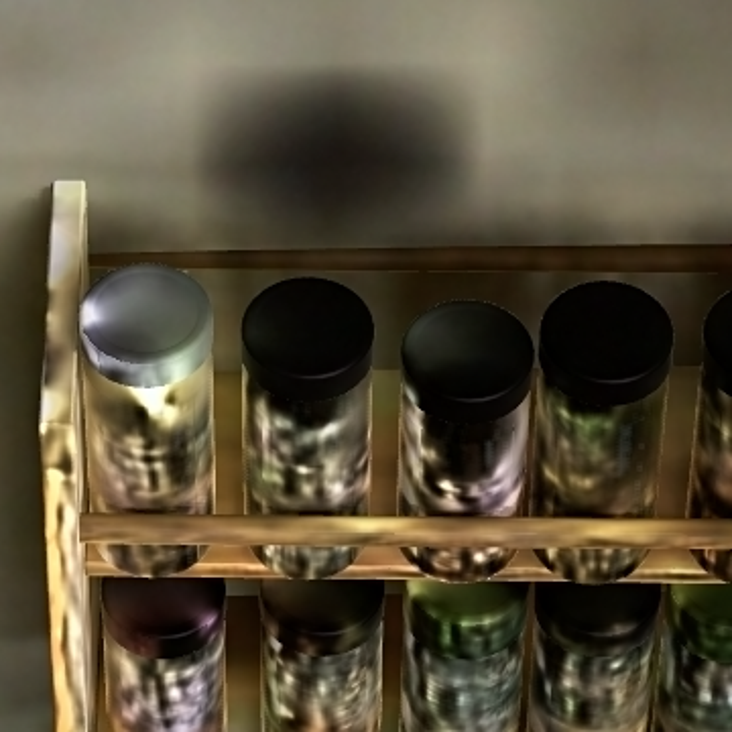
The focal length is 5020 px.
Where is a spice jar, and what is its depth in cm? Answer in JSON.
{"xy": [330, 436], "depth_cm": 161.2}
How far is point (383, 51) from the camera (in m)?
1.607
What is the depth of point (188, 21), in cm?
159.6
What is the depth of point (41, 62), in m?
1.611
